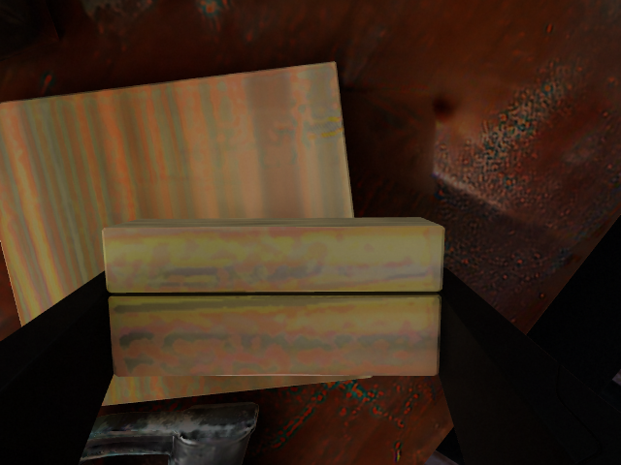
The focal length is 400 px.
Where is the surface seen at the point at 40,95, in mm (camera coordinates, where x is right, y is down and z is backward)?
(-110, -56, -162)

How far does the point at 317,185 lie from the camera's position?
14.7 centimetres

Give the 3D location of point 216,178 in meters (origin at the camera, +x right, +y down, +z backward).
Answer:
(-0.035, -0.020, -0.147)

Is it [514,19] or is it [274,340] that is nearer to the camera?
[274,340]

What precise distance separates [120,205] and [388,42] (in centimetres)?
12.2

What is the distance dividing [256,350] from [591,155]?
6.28 inches

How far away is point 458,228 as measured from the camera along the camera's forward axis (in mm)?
169

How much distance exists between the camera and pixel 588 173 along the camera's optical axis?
0.543 feet

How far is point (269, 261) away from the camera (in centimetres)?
8.6

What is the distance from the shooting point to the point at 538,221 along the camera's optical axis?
168 millimetres

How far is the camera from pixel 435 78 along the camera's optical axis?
0.160m

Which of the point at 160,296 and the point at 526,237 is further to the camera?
the point at 526,237

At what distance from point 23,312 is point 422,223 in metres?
0.155

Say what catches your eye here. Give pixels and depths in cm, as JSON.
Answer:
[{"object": "small pale wood block", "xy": [158, 282], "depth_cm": 8.6}]

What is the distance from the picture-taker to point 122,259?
86 mm

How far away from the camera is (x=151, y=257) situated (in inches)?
3.37

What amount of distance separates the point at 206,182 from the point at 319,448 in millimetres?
131

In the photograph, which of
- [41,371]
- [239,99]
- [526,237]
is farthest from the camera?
[526,237]
